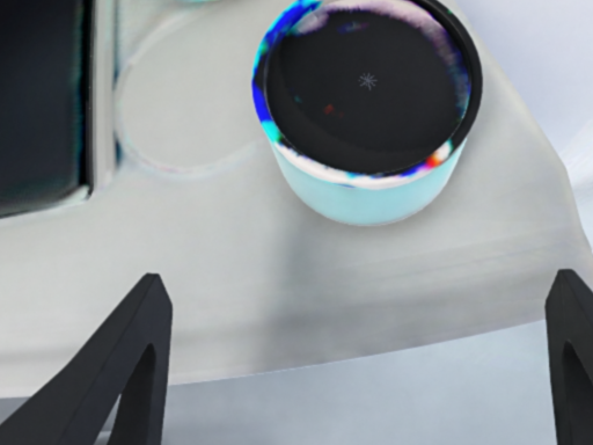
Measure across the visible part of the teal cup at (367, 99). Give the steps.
Real size ≈ 6.1 cm
Edges: (270, 143), (478, 51)
Size in pixels = sqrt((478 - 270)^2 + (143 - 51)^2) = 227 px
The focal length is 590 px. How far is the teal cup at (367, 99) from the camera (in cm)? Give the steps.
Depth = focal length * real size / size in pixels = 590 * 6.1 / 227 = 15.9 cm
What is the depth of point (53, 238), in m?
0.20
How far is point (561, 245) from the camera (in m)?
0.19
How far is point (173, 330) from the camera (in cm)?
18.2
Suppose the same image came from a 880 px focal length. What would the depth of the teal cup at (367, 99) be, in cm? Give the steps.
Depth = focal length * real size / size in pixels = 880 * 6.1 / 227 = 23.6 cm
